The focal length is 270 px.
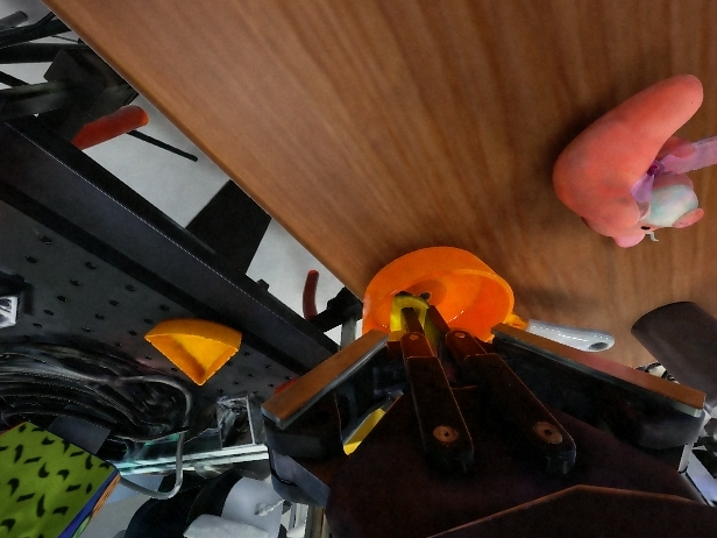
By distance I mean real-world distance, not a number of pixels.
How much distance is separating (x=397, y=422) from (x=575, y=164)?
119 mm

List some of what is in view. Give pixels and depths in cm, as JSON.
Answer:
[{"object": "yellow wedge tray", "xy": [208, 342], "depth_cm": 22.4}, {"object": "pink toy", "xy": [625, 148], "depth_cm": 9.9}]

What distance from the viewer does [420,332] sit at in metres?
0.131

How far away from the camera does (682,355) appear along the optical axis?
172 mm

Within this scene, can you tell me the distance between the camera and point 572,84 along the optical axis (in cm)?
10.9

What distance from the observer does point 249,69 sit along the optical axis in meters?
0.107

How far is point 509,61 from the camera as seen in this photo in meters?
0.105

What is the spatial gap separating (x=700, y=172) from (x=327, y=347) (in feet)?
0.878

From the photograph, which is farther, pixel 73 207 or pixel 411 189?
pixel 73 207

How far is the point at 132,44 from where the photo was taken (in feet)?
0.337

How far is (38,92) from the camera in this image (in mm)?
137

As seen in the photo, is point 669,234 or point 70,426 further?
point 70,426

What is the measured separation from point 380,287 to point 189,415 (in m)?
0.272

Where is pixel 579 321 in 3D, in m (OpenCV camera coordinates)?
(0.168, 0.040, 0.202)

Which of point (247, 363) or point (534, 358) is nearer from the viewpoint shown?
point (534, 358)

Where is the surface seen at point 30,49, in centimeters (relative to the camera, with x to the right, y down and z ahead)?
(-52.1, -34.9, 44.1)

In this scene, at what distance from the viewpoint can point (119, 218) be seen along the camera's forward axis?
170 mm

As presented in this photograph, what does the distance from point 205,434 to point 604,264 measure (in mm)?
418
